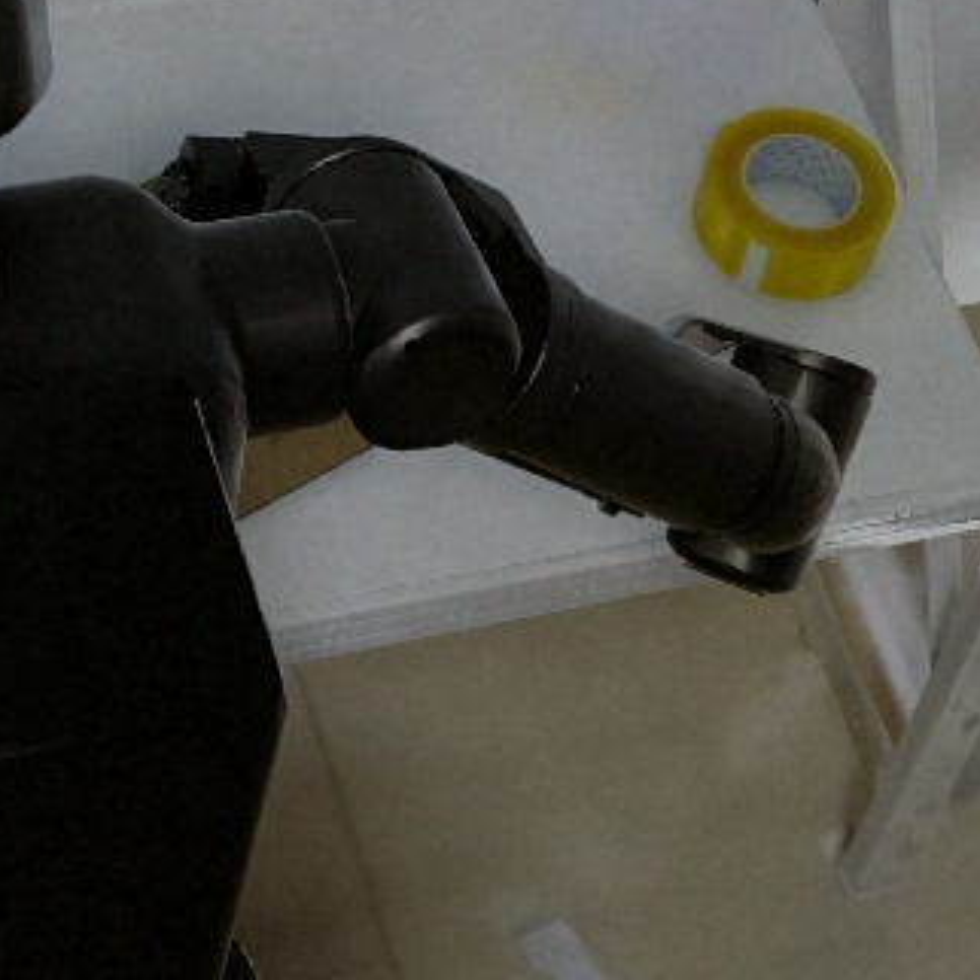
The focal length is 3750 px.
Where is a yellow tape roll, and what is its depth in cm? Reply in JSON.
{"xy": [844, 162], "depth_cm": 248.5}
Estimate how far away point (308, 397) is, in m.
1.670
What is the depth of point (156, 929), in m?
1.478
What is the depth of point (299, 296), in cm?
166.0
